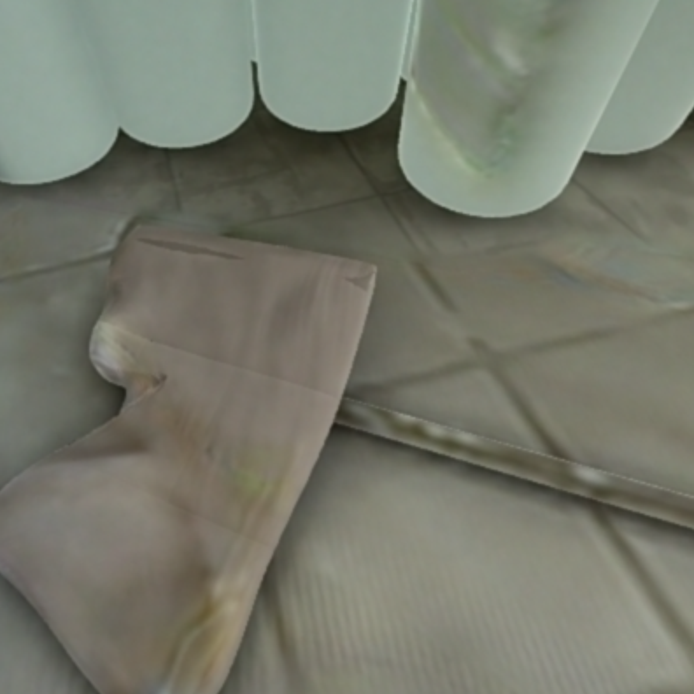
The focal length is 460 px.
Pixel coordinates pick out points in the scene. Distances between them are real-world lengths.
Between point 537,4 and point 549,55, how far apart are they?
1.6cm

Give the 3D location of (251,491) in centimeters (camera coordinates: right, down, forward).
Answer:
(-2.6, 3.7, 11.7)

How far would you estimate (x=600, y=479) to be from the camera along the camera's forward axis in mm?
135

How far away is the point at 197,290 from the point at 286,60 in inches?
5.16

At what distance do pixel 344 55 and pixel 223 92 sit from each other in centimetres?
5.8

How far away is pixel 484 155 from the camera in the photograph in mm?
175

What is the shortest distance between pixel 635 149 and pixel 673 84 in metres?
0.031

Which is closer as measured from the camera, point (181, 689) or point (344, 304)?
point (181, 689)

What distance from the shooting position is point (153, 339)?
0.139 metres

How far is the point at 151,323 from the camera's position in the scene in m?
0.139

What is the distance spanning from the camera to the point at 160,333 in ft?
0.456

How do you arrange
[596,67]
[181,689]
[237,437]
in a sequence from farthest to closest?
1. [596,67]
2. [237,437]
3. [181,689]

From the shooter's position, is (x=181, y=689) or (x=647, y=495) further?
(x=647, y=495)

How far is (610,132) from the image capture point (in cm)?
22.1

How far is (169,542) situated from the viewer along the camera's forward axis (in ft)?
0.366

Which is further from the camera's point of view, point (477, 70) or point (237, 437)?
point (477, 70)

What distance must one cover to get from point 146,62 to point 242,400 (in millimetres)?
155

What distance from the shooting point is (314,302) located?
0.444 feet

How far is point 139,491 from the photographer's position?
0.367ft

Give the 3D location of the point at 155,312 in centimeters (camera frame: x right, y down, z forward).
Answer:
(-6.3, -1.1, 14.0)

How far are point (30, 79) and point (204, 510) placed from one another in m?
0.179

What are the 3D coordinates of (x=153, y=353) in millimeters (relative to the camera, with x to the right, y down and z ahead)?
(-62, 2, 137)

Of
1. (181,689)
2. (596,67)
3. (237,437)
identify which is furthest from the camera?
(596,67)
